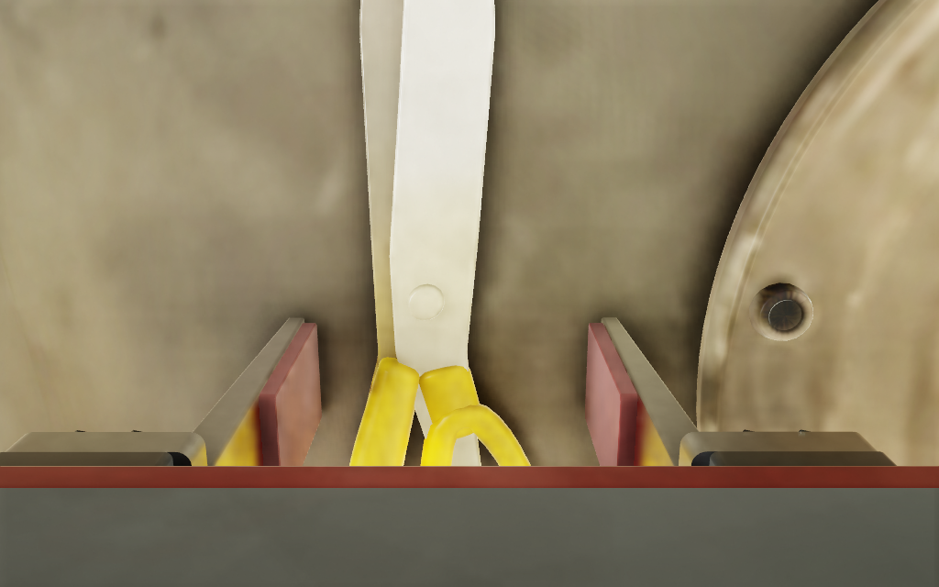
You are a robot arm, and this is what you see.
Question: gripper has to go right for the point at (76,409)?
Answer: Nope

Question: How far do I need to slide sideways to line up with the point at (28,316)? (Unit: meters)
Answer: It's 0.099 m left.

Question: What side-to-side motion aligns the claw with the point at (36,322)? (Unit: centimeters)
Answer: About 9.7 cm left.

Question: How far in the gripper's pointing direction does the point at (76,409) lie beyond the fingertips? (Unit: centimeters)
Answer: 0.6 cm more.

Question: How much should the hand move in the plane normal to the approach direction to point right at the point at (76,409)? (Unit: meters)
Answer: Move 0.090 m left and 0.012 m down.

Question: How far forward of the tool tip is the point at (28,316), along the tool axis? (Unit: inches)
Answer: Estimated 0.3 in.

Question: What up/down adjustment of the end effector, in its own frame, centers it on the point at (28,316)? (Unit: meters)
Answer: Move 0.010 m up.

